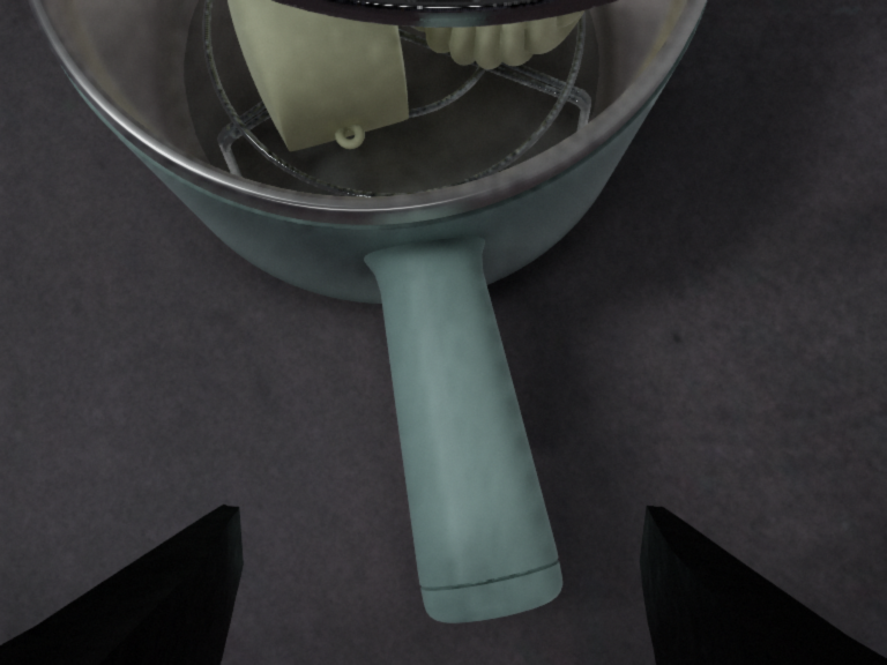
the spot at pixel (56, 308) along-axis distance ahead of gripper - 13.5 cm
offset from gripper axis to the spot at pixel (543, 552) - Right: 2.1 cm, down: 3.5 cm
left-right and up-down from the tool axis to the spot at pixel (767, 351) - Right: 9.6 cm, down: 2.3 cm
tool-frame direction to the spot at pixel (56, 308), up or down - Down
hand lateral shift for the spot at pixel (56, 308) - Left: 11.7 cm
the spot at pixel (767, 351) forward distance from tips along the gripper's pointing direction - 12.7 cm
